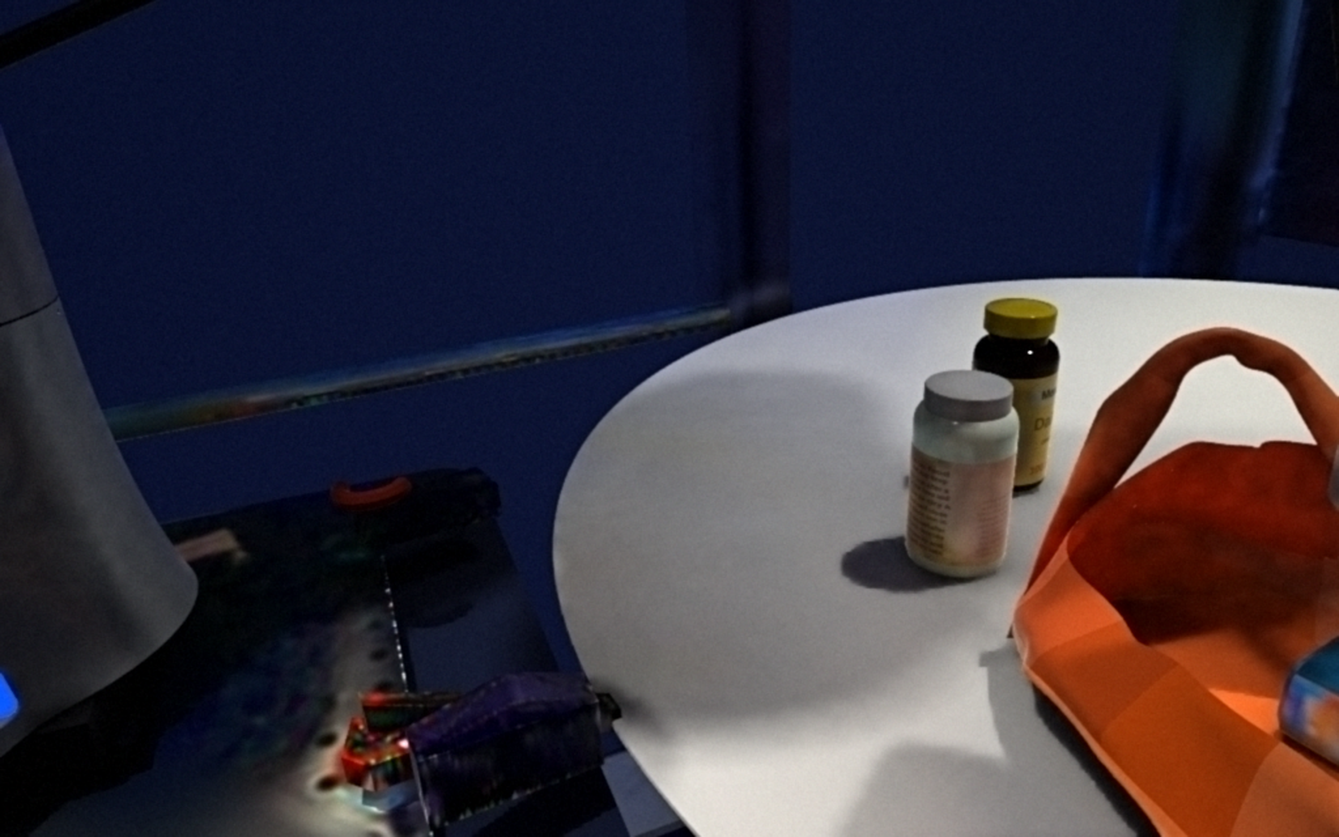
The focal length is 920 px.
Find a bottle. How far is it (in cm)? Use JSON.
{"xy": [939, 509], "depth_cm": 45.8}
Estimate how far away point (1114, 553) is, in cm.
43.3
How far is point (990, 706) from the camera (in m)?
0.384
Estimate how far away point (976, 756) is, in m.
0.359
